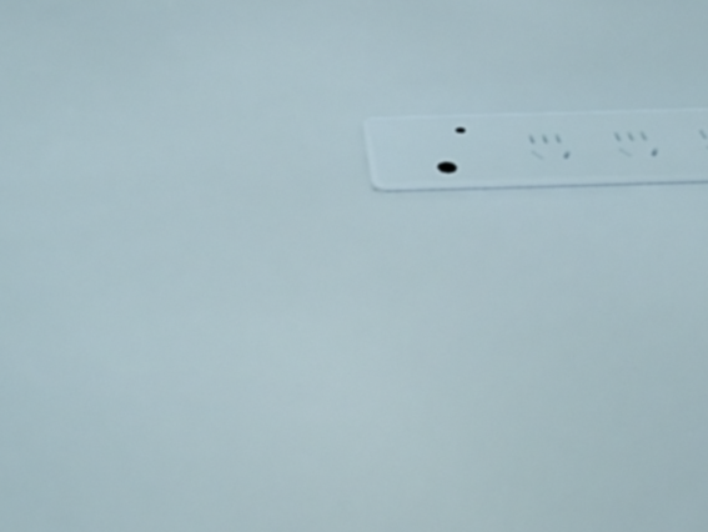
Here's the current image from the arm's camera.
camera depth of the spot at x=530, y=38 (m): 0.513
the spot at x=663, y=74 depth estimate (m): 0.482
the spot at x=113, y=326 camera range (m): 0.324
